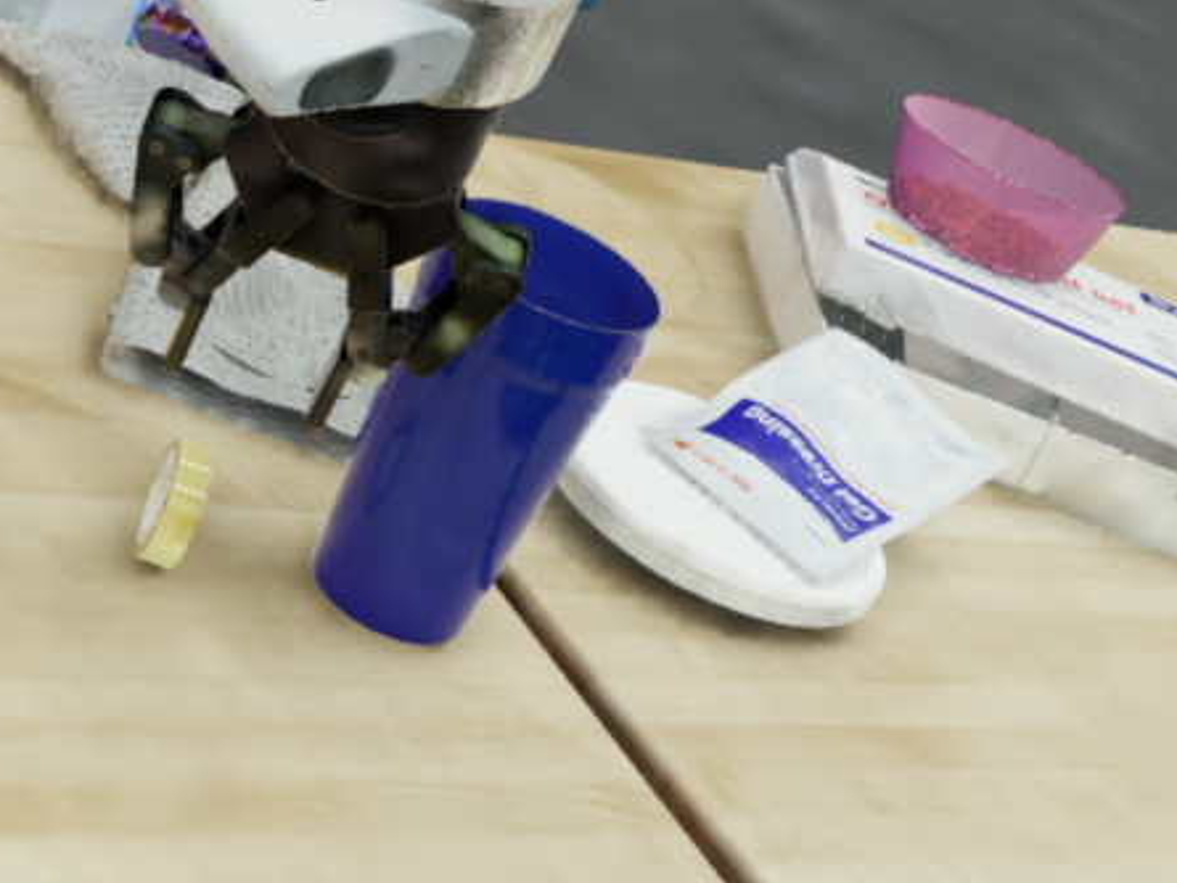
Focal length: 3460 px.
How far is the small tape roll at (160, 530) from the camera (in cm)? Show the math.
Real size ≈ 4.5 cm
Opposite edges: (154, 562), (194, 441)
Apparent size = √((194 − 154)² + (562 − 441)²) = 127 px
Depth = focal length × real size ÷ apparent size = 3460 × 4.5 ÷ 127 = 122.6 cm
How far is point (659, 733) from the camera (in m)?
1.298
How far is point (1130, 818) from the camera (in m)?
1.398
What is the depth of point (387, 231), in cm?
115.5
